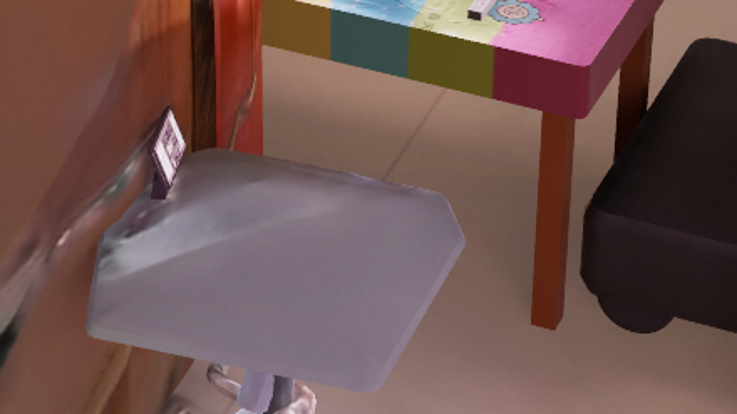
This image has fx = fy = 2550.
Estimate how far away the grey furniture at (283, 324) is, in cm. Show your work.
Physical size ≈ 42.4 cm
Endpoints: (90, 292), (405, 345)
Apparent size = √((405 - 90)² + (345 - 292)²) = 319 px
Distance = focal length · physical size / apparent size = 2550 · 42.4 / 319 = 338.9 cm
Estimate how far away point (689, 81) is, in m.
4.14
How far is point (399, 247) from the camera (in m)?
3.47
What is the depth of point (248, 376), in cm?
355.9
